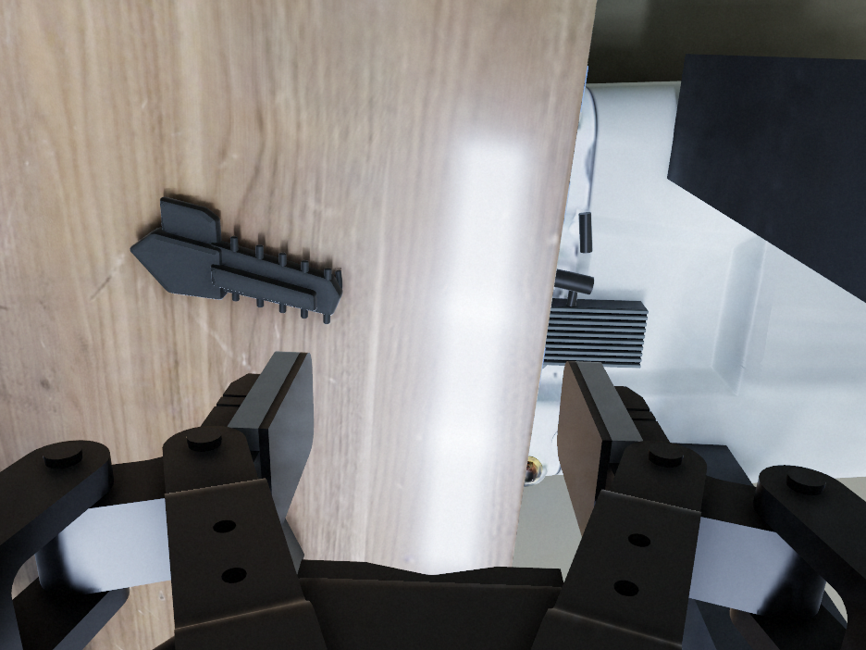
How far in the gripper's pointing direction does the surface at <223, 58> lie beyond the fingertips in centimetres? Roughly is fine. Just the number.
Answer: 30
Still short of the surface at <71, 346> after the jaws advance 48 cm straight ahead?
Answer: No.
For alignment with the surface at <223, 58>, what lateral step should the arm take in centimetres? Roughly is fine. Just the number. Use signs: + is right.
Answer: -12
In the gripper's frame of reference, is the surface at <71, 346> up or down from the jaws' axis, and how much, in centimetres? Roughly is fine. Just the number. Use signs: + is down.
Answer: 10
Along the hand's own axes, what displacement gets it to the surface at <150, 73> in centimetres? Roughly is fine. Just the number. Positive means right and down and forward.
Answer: (-16, -6, 30)
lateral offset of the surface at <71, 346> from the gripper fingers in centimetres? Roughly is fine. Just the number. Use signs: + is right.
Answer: -23
